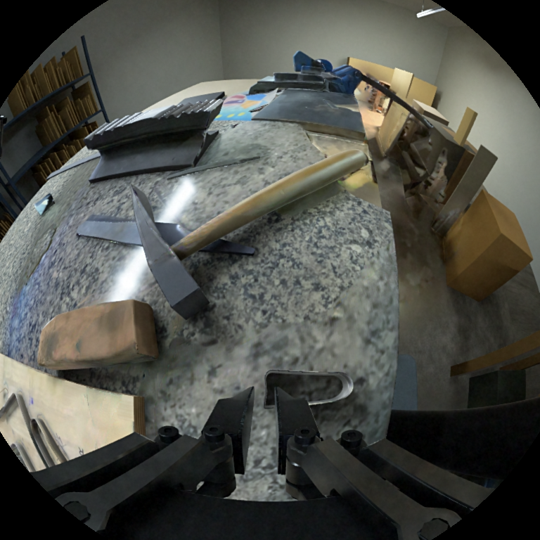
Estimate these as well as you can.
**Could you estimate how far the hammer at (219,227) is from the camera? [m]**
0.173 meters

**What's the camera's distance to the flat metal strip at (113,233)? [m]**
0.199 meters

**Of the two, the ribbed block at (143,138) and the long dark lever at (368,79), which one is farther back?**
the long dark lever

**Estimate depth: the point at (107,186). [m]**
0.260 meters

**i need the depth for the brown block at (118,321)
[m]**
0.122 meters

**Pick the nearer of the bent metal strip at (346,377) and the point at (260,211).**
the bent metal strip at (346,377)

